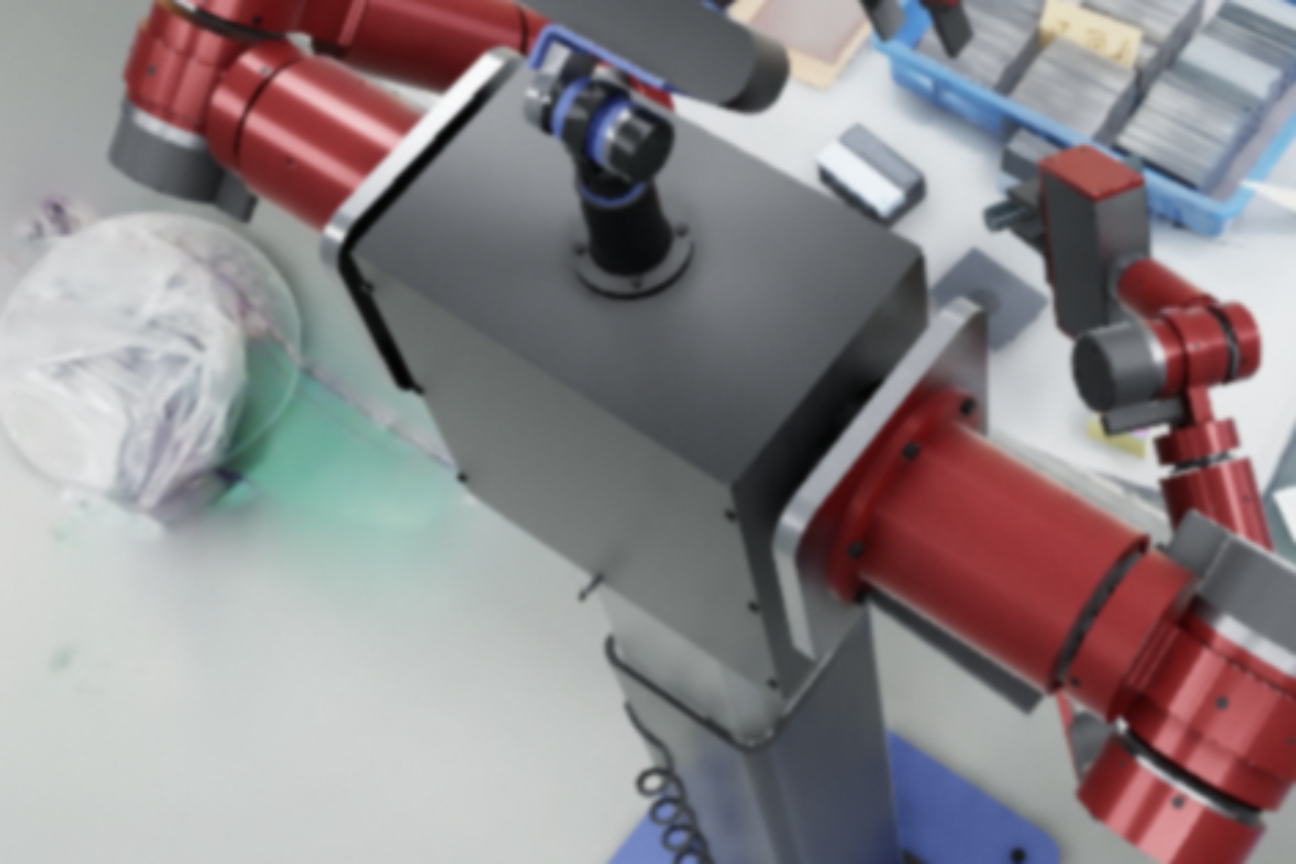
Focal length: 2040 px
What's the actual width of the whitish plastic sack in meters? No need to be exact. About 0.4 metres
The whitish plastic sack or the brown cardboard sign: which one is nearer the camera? The brown cardboard sign
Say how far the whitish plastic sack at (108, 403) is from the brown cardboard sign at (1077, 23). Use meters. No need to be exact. About 1.4 metres
